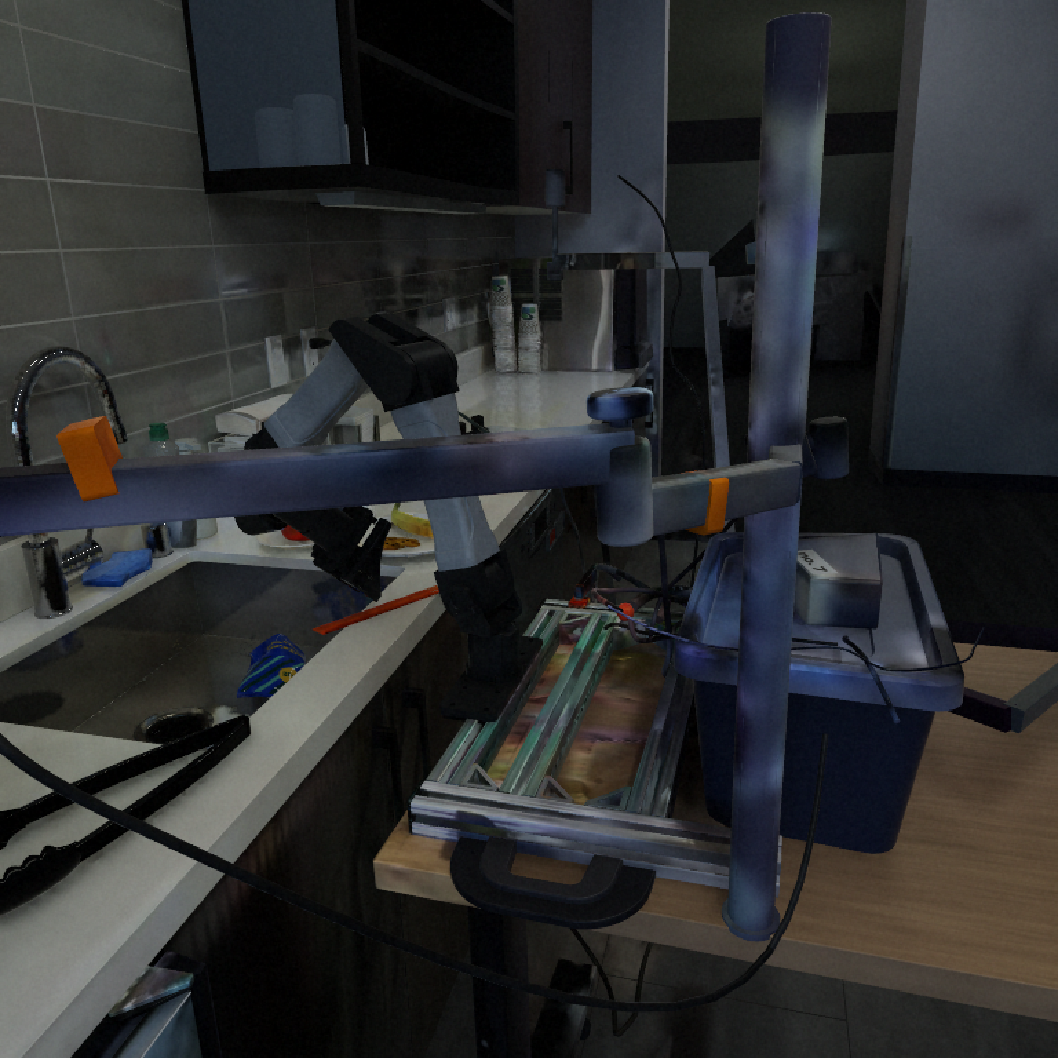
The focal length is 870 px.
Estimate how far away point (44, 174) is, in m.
1.32
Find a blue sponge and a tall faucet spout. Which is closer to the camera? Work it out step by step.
Blue sponge: at (139, 564), depth ≈ 143.6 cm
Tall faucet spout: at (64, 356), depth ≈ 129.1 cm
Compare the depths: 129.1 < 143.6
Closer to the camera: tall faucet spout
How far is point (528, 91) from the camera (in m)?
2.62
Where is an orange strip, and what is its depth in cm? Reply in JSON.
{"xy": [347, 621], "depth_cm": 123.6}
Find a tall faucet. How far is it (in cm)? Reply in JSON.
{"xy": [53, 604], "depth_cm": 127.4}
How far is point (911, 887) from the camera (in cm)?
75.8
